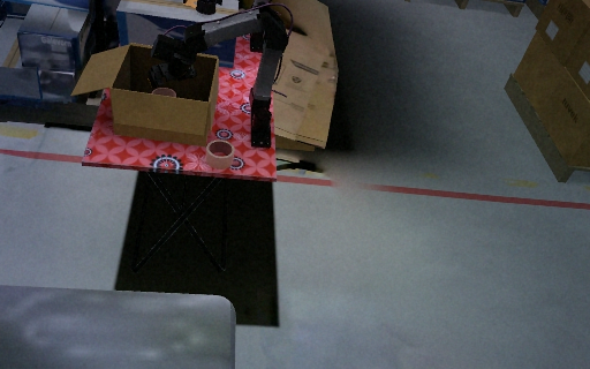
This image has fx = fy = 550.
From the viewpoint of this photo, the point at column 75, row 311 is 3.1 feet away.
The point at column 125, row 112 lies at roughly 5.7 feet from the camera.
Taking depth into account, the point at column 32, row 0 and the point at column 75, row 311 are 7.5 feet apart.
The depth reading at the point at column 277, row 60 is 5.7 feet.
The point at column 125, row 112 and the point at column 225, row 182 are 3.6 feet apart.
